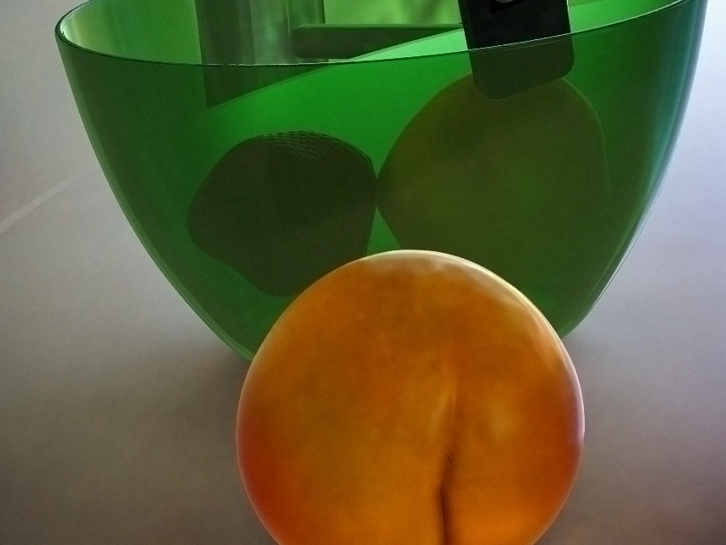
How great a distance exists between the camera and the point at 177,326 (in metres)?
0.430

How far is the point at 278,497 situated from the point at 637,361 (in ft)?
0.445

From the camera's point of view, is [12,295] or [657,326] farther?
[12,295]

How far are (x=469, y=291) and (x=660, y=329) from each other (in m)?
0.133

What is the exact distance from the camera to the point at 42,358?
41.7 centimetres

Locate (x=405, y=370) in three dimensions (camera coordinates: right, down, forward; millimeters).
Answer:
(7, 16, 268)

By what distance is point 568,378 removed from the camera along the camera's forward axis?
0.933 feet

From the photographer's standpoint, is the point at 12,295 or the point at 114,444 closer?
the point at 114,444

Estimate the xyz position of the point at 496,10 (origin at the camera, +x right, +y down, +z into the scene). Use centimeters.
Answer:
(2.9, -5.6, 35.1)

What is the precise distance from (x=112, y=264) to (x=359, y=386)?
0.750 ft

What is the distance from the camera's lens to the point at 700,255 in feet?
1.473

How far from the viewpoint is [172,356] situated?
410 mm

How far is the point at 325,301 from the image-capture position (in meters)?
0.280

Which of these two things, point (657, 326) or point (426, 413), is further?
point (657, 326)

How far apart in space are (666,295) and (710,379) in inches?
2.14

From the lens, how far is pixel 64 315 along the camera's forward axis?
44.5 cm

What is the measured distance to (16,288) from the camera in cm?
47.0
